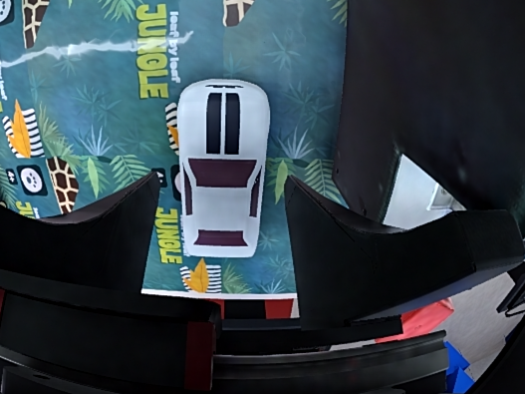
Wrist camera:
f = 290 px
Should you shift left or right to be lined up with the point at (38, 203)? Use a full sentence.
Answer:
The point at (38, 203) is positioned to the gripper's left.
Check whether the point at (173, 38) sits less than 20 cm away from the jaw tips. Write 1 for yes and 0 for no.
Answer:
1
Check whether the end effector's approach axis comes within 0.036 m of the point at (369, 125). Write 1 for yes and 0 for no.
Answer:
0
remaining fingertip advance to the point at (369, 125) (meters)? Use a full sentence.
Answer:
The forward distance from the fingertips along the gripper's pointing direction to the point at (369, 125) is 0.015 m.
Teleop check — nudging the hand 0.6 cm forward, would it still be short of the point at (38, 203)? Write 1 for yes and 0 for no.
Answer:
1
